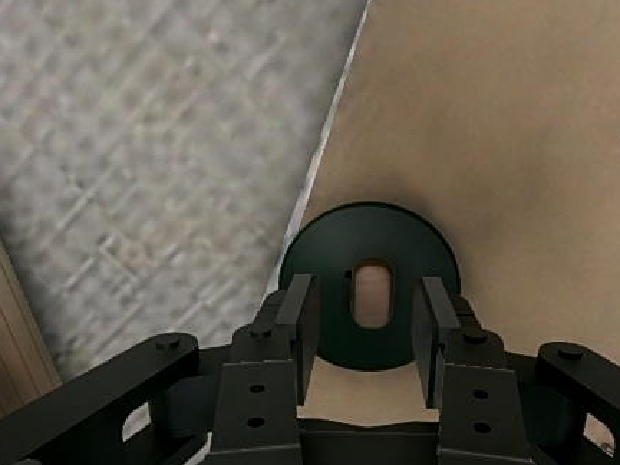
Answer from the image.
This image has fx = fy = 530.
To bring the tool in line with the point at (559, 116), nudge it right.
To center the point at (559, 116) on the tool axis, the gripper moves 2.4 in right and 2.1 in up.
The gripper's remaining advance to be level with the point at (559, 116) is 1.5 in.
